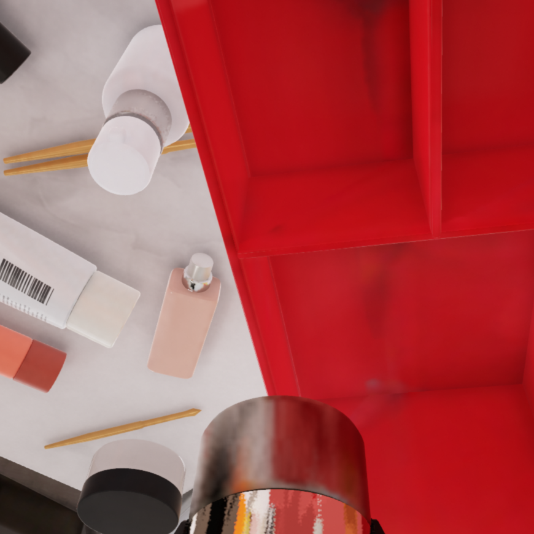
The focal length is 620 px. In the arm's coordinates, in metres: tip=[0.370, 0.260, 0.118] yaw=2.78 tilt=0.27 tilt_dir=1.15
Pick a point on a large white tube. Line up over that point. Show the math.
Large white tube: pixel (51, 281)
Going straight down, the gripper lands at: (283, 450)
Error right in the image ≈ -0.142 m
Error up in the image ≈ -0.102 m (measured in the arm's xy plane; from this camera angle, the point appears above the landing spot)
Image right, in the arm's axes = (cos(yaw), sin(yaw)) = (cos(2.78), sin(2.78)) = (-0.935, 0.354)
Image up, in the arm's axes = (-sin(yaw), cos(yaw)) = (-0.354, -0.935)
Move = error right × image right + error up × image up = -0.142 × (-0.935, 0.354) + (-0.102) × (-0.354, -0.935) = (0.169, 0.045) m
Target = tip + move = (0.370, 0.260) + (0.169, 0.045) = (0.539, 0.305) m
Distance to move = √(0.169² + 0.045²) = 0.175 m
Lined up to begin with (within 0.02 m)? 0.175 ≥ 0.02, so no
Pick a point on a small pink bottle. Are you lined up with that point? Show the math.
Small pink bottle: pixel (177, 334)
Going straight down, the gripper lands at: (283, 450)
Error right in the image ≈ -0.078 m
Error up in the image ≈ -0.156 m (measured in the arm's xy plane; from this camera angle, the point appears above the landing spot)
Image right, in the arm's axes = (cos(yaw), sin(yaw)) = (cos(2.78), sin(2.78)) = (-0.935, 0.354)
Image up, in the arm's axes = (-sin(yaw), cos(yaw)) = (-0.354, -0.935)
Move = error right × image right + error up × image up = -0.078 × (-0.935, 0.354) + (-0.156) × (-0.354, -0.935) = (0.128, 0.118) m
Target = tip + move = (0.370, 0.260) + (0.128, 0.118) = (0.498, 0.378) m
Distance to move = √(0.128² + 0.118²) = 0.174 m
Lined up (within 0.02 m)? 0.174 ≥ 0.02, so no
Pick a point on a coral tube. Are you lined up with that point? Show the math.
Coral tube: pixel (3, 347)
Going straight down, the gripper lands at: (283, 450)
Error right in the image ≈ -0.197 m
Error up in the image ≈ -0.171 m (measured in the arm's xy plane; from this camera angle, the point appears above the landing spot)
Image right, in the arm's axes = (cos(yaw), sin(yaw)) = (cos(2.78), sin(2.78)) = (-0.935, 0.354)
Image up, in the arm's axes = (-sin(yaw), cos(yaw)) = (-0.354, -0.935)
Move = error right × image right + error up × image up = -0.197 × (-0.935, 0.354) + (-0.171) × (-0.354, -0.935) = (0.245, 0.090) m
Target = tip + move = (0.370, 0.260) + (0.245, 0.090) = (0.615, 0.350) m
Distance to move = √(0.245² + 0.090²) = 0.261 m
Lined up (within 0.02 m)? 0.261 ≥ 0.02, so no
